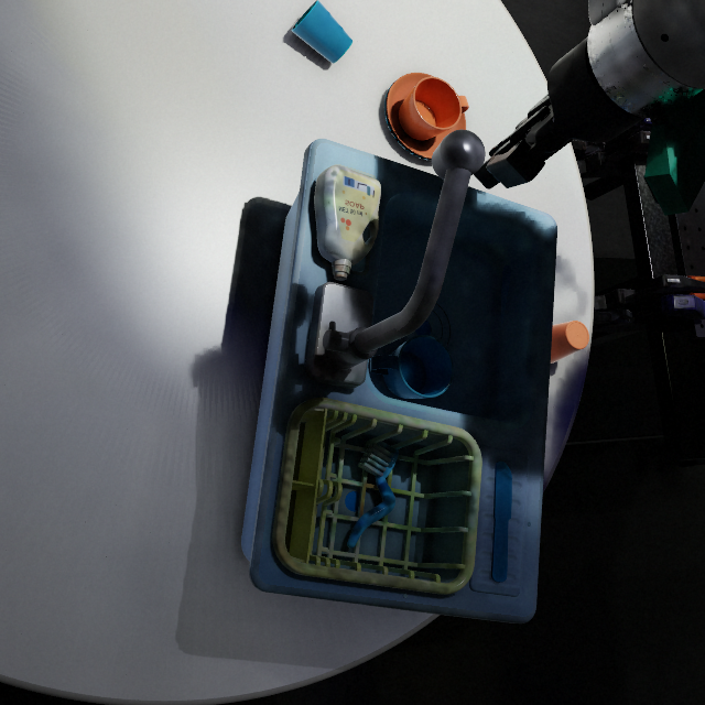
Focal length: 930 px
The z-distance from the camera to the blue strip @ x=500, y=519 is 81.2 centimeters.
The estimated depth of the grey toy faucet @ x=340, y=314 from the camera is 77.3 centimeters.
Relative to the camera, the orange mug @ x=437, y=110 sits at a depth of 98.6 centimeters.
